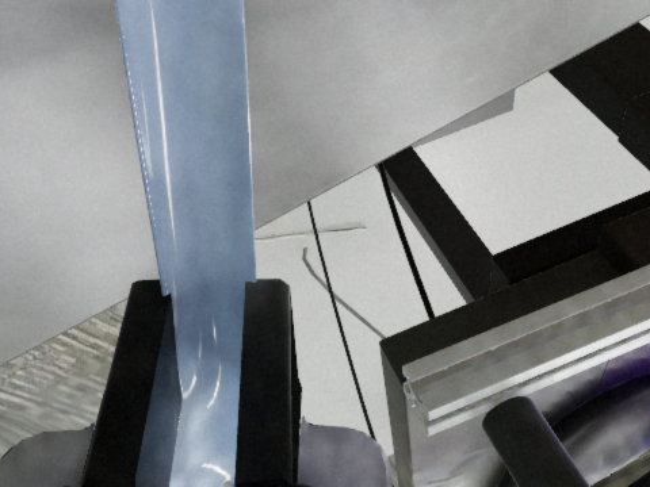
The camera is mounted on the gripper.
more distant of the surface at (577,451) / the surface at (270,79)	the surface at (577,451)
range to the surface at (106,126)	203 mm
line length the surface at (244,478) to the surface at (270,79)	151 mm
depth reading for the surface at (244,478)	85 mm
